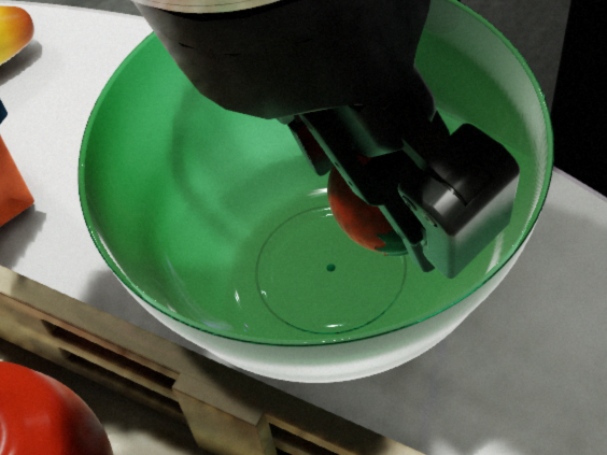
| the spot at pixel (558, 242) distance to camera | 40.1 centimeters. |
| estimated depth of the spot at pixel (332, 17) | 23.8 centimeters. |
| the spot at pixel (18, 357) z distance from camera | 38.6 centimeters. |
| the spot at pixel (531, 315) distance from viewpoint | 38.4 centimeters. |
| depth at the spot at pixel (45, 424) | 30.6 centimeters. |
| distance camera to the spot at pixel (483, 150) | 27.6 centimeters. |
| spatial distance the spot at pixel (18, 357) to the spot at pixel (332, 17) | 20.8 centimeters. |
